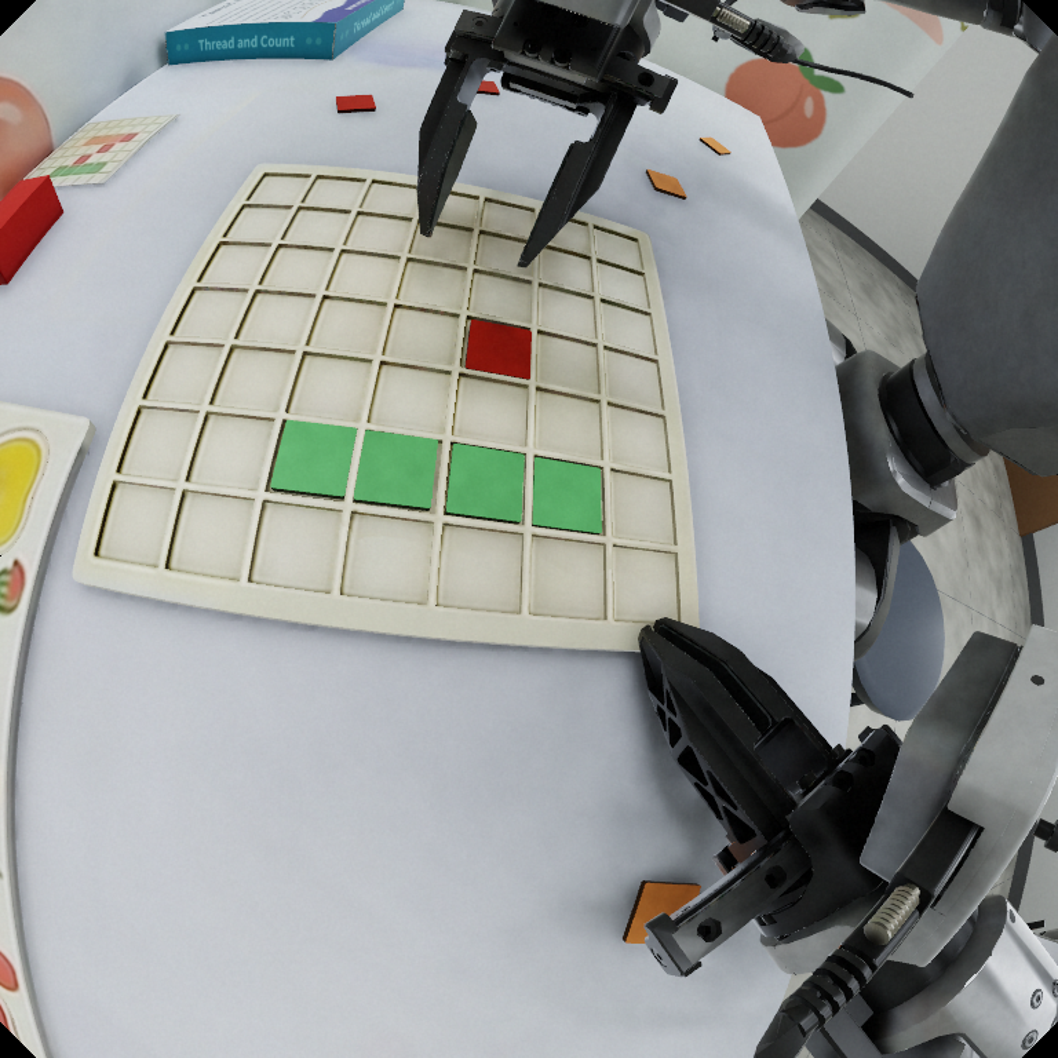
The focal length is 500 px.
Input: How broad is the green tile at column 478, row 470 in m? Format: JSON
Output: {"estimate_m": 0.025}
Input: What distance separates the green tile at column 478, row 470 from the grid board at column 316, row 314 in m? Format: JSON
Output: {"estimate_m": 0.089}
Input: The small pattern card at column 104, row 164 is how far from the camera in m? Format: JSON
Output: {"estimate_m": 0.161}
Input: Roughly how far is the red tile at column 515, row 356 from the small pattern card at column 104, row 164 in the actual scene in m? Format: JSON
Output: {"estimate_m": 0.294}
